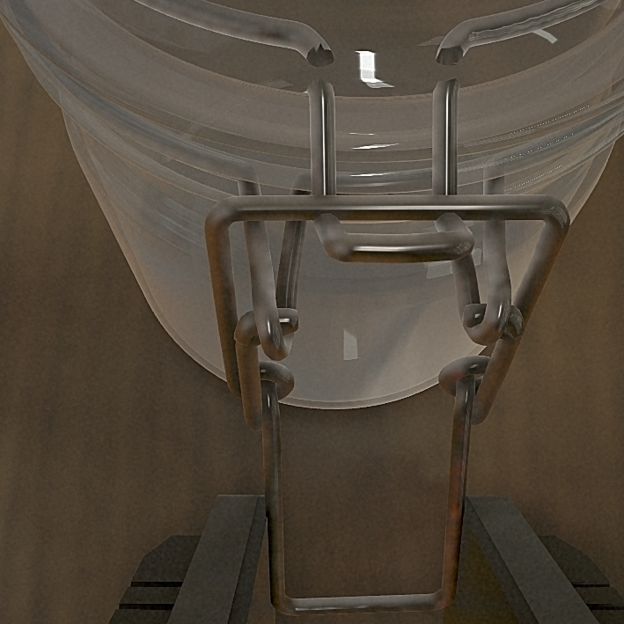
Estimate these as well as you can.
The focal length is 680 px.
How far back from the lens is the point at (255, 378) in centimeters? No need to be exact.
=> 6 centimeters
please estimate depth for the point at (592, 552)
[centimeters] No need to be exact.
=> 12 centimeters
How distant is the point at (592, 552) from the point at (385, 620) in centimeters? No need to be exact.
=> 4 centimeters
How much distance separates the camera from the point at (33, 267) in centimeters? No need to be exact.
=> 14 centimeters
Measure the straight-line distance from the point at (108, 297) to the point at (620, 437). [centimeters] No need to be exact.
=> 10 centimeters
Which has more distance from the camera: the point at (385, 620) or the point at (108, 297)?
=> the point at (108, 297)
